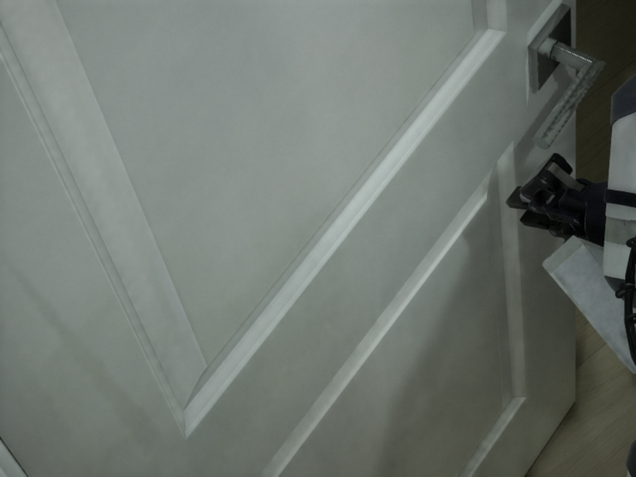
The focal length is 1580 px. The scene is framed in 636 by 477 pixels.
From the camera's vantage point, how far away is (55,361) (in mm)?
1086

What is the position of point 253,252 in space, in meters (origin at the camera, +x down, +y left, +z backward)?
(0.011, 0.052, -1.273)

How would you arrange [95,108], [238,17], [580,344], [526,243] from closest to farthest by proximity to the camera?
1. [95,108]
2. [238,17]
3. [526,243]
4. [580,344]

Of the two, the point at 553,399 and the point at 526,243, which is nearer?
the point at 526,243

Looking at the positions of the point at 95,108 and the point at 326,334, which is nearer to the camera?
the point at 95,108

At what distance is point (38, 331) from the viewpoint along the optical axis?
1052 millimetres

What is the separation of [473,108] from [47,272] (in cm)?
60.4

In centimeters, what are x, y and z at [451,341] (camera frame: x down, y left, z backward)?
(11.7, -15.2, -178.8)

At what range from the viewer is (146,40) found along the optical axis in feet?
3.319

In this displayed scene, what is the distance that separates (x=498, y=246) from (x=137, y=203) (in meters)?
0.780

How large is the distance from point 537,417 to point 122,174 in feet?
4.249

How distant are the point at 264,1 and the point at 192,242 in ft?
0.631

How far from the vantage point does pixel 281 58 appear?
116.8 cm

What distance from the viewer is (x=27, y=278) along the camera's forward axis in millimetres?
1013

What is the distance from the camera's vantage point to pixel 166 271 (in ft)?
3.833

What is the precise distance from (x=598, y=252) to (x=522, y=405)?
0.913 m

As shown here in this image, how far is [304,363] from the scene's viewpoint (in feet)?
4.765

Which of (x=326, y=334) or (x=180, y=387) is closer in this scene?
(x=180, y=387)

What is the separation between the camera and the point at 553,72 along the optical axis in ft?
5.437

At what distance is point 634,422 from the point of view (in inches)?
93.10

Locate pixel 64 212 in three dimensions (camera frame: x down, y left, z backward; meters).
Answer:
(-0.017, 0.163, -1.014)

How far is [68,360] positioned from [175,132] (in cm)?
17.6

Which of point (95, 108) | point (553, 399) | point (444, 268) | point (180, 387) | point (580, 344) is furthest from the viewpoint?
point (580, 344)
